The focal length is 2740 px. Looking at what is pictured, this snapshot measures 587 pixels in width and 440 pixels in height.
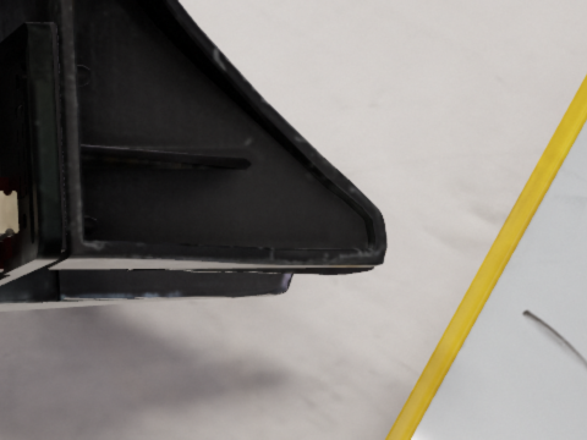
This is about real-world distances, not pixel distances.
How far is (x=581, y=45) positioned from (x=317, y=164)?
8.04 inches

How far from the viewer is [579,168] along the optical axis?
66.7 centimetres

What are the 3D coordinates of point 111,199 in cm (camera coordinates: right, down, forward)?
(-3.9, -0.4, 59.6)

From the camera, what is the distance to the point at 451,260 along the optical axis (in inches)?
28.57

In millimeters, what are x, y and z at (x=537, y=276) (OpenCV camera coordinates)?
(58, 14, 657)

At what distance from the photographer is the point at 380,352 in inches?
27.53

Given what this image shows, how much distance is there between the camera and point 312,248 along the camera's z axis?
609mm

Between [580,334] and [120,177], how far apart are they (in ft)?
0.40

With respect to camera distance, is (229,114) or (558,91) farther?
(558,91)

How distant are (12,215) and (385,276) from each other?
0.17 m

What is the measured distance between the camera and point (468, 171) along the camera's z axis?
0.75 meters

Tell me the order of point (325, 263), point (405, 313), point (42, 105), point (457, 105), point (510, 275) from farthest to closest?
point (457, 105), point (405, 313), point (510, 275), point (325, 263), point (42, 105)

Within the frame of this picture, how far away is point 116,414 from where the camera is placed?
2.241ft

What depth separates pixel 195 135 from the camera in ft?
1.99

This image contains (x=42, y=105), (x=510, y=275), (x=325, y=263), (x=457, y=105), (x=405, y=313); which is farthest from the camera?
(x=457, y=105)

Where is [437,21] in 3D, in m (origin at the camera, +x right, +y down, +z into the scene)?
(0.042, -0.058, 0.806)

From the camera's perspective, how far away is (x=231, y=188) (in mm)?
607

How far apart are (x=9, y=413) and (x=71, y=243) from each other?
122 millimetres

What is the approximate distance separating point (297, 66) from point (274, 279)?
0.13 m

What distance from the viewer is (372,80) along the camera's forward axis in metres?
0.79

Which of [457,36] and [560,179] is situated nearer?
[560,179]

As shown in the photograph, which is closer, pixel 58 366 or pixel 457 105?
pixel 58 366

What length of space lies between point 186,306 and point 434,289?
0.07m
